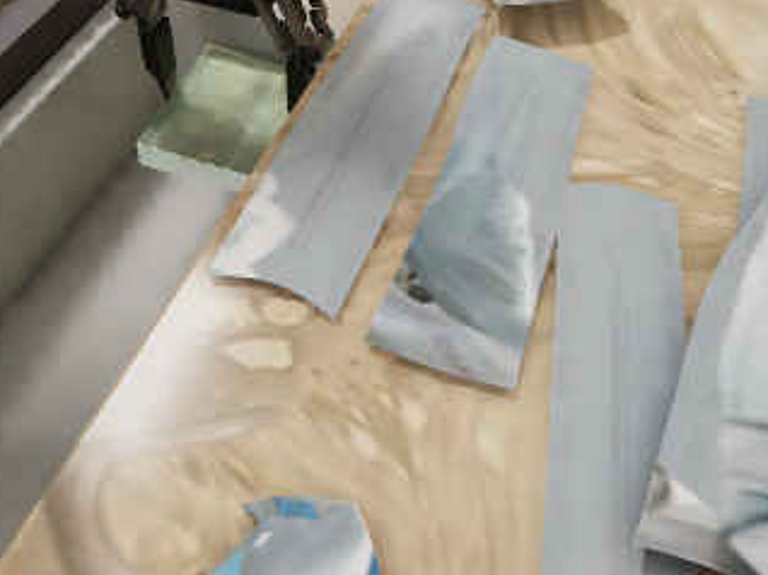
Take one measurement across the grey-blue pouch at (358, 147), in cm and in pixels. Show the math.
True size ≈ 5.6 cm
Edge pixels: (299, 116), (407, 173)
Size in pixels = √((407 − 299)² + (173 − 116)²) = 122 px
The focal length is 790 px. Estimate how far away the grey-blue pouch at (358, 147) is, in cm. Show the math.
Depth = focal length × true size ÷ size in pixels = 790 × 5.6 ÷ 122 = 36.3 cm
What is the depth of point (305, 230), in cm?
31.1
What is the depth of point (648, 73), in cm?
40.3
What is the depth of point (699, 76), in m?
0.406
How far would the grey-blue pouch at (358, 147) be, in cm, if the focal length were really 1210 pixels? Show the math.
Depth = focal length × true size ÷ size in pixels = 1210 × 5.6 ÷ 122 = 55.5 cm
